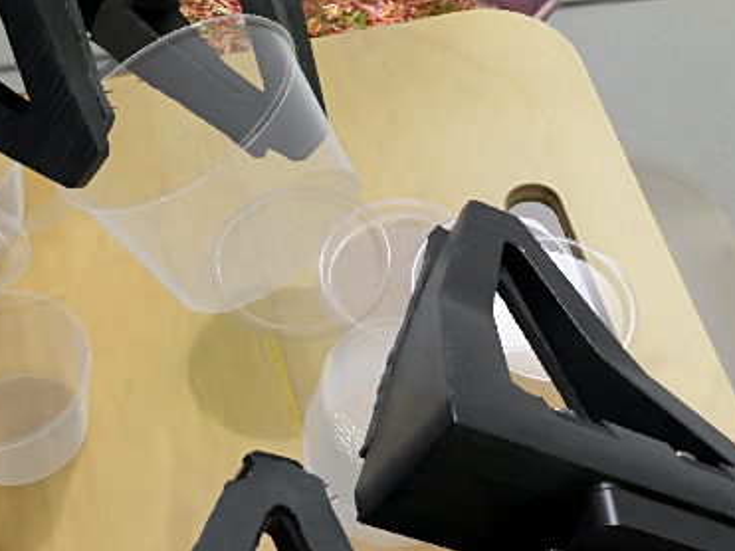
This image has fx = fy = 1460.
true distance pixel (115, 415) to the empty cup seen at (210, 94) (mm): 203
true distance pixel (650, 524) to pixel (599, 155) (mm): 332
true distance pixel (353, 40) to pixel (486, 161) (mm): 72
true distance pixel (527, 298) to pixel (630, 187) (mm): 263
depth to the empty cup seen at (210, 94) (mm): 255
